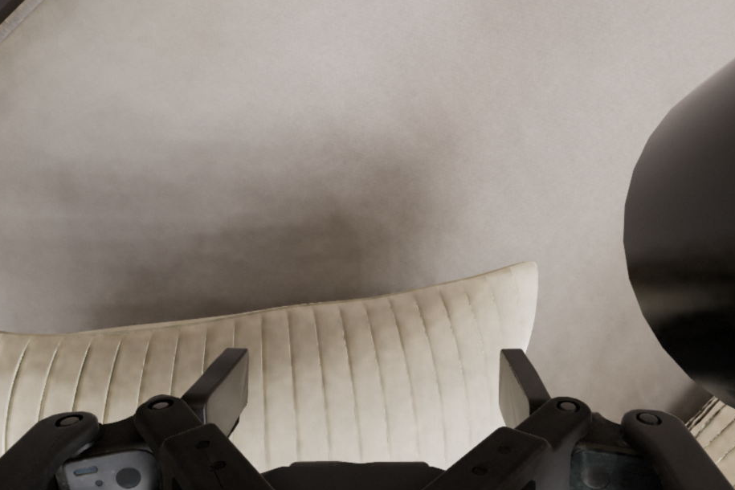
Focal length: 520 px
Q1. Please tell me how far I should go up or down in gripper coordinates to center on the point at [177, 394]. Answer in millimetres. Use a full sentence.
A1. In the end effector's frame, the vertical correction needed to align with the point at [177, 394] is 27 millimetres down.

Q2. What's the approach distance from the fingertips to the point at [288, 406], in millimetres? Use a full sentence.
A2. The along-axis distance from the fingertips to the point at [288, 406] works out to 27 millimetres.

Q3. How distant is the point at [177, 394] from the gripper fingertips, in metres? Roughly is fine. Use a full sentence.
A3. The point at [177, 394] lies roughly 0.09 metres from the fingertips.

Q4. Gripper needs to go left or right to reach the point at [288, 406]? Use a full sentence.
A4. Aligning the TCP with the point at [288, 406] requires a shift to the left.

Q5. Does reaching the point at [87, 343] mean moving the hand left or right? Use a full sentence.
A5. For alignment with the point at [87, 343], the direction of travel is left.

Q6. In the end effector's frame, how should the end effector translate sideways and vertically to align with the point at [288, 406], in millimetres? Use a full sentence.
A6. To center the point at [288, 406] on the tool axis, the gripper moves 38 millimetres left and 34 millimetres down.

